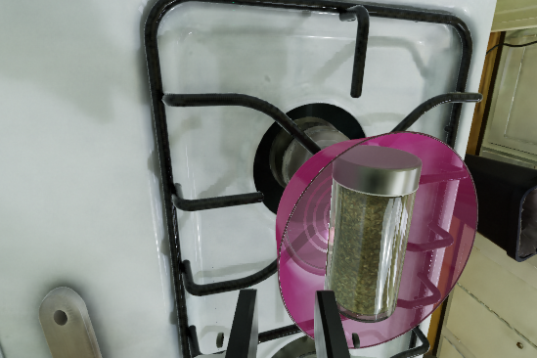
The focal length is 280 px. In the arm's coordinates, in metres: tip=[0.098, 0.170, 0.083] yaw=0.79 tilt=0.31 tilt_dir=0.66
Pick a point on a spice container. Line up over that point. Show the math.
Spice container: pixel (370, 226)
Where the gripper would land: (238, 191)
Error right in the picture: about 0.050 m
Error up in the picture: about 0.017 m (measured in the arm's xy plane; from this camera angle, the point appears below the landing spot)
Picture right, in the arm's axes = (cos(yaw), sin(yaw)) = (cos(0.79), sin(0.79)) = (0.704, 0.710)
Picture up, in the arm's axes = (-sin(yaw), cos(yaw)) = (-0.710, 0.704)
Move = error right * picture right + error up * picture up = 0.050 * (0.704, 0.710) + 0.017 * (-0.710, 0.704) = (0.023, 0.047) m
New position = tip + move = (0.098, 0.170) + (0.023, 0.047) = (0.121, 0.217) m
Length of the move = sqrt(0.023^2 + 0.047^2) = 0.052 m
Already lined up (within 0.02 m)? 0.052 >= 0.02, so no
